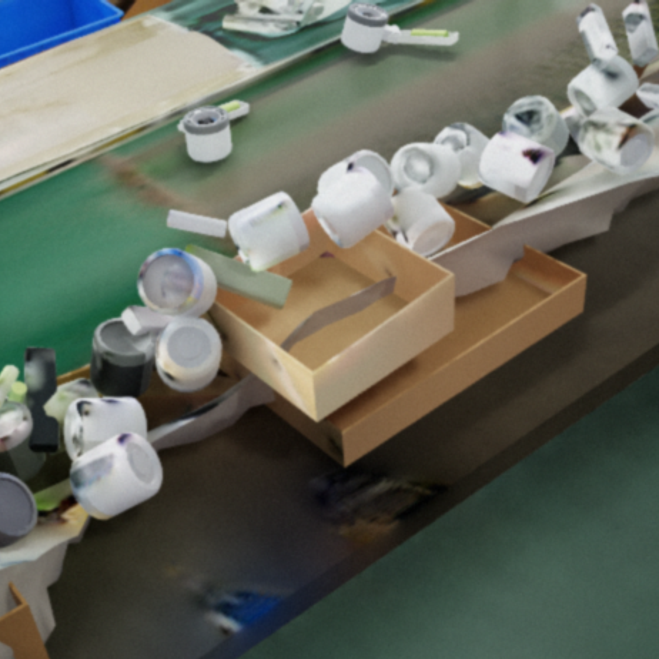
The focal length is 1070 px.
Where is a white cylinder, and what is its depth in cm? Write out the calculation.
Pixel: (184, 285)
Edge pixels: (140, 269), (214, 299)
Size in pixels = √((214 − 140)² + (299 − 269)²) = 80 px
Physical size ≈ 7.3 cm
Distance from the camera = focal length × physical size ÷ size in pixels = 1070 × 7.3 ÷ 80 = 97.6 cm
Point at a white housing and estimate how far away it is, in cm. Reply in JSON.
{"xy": [365, 17], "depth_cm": 150.4}
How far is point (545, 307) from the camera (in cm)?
99.4
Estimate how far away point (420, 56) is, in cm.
152.2
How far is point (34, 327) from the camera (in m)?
1.158
